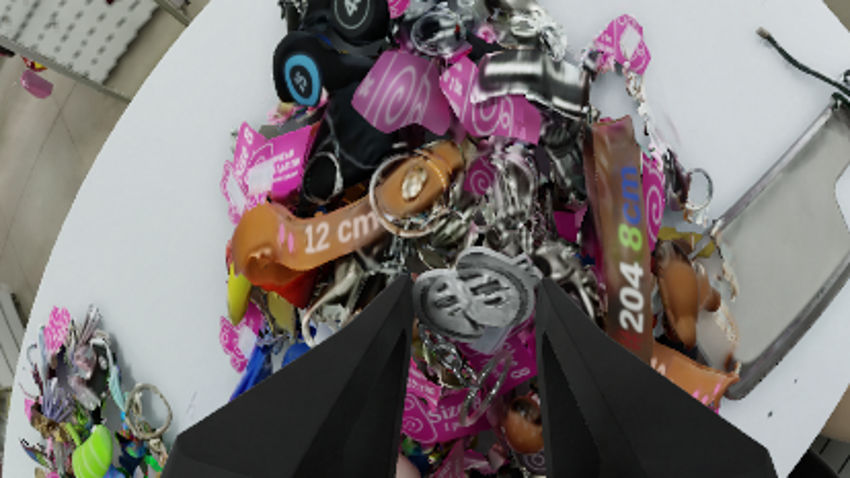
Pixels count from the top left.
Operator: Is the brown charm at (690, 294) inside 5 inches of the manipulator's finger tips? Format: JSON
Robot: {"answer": true}
